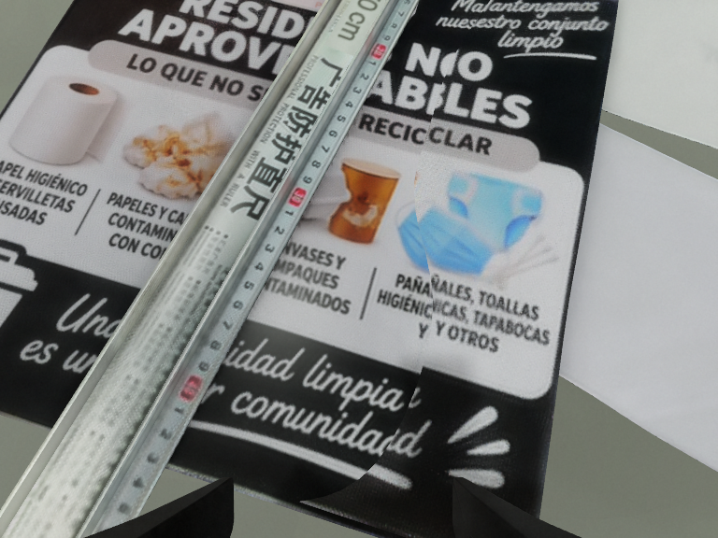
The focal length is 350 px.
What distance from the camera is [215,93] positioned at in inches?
7.57

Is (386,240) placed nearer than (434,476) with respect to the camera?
No

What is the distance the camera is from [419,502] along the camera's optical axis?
0.467 feet

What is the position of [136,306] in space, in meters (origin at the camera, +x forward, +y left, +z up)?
(0.153, 0.098, -0.017)

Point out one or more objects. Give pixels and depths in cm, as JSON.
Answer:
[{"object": "black printed poster", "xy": [511, 200], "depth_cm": 17.7}, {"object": "long silver metal ruler", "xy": [183, 299], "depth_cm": 16.0}]

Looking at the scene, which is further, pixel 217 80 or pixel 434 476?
pixel 217 80

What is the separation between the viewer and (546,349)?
15.7 centimetres

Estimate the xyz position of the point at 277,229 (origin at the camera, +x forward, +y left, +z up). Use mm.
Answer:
(170, 40, 20)

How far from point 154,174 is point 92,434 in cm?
12.4

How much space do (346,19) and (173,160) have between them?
5.10 inches

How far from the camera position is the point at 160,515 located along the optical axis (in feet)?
0.22

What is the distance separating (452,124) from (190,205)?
0.478ft

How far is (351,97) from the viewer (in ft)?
0.62

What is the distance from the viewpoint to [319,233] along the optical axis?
17.3 cm

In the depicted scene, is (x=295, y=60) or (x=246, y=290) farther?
(x=295, y=60)

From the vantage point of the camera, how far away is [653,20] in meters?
0.20

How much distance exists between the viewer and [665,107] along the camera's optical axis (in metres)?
0.19

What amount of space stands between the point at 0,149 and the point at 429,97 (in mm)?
231
